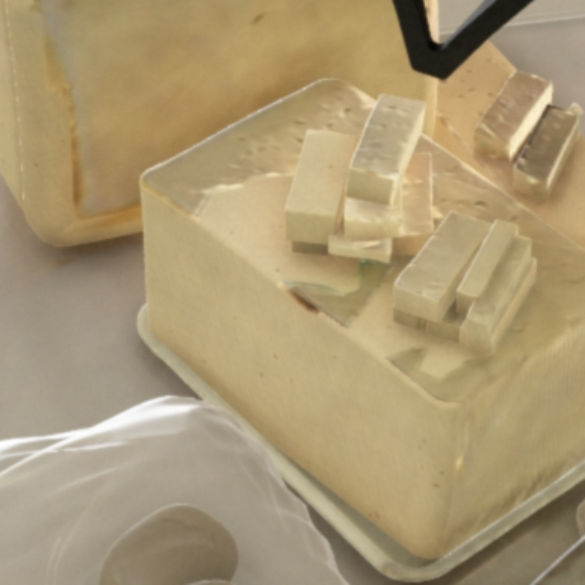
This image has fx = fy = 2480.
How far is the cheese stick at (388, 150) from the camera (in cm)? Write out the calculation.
True size ≈ 2.1 cm
Endpoints: (359, 139), (409, 158)
Size in the image = √((409 − 359)² + (158 − 139)²) = 53 px
Distance from the camera = focal length × true size / size in the image = 2480 × 2.1 / 53 = 98.3 cm
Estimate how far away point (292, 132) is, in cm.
100.4
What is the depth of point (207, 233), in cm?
95.6
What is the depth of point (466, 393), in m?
0.892
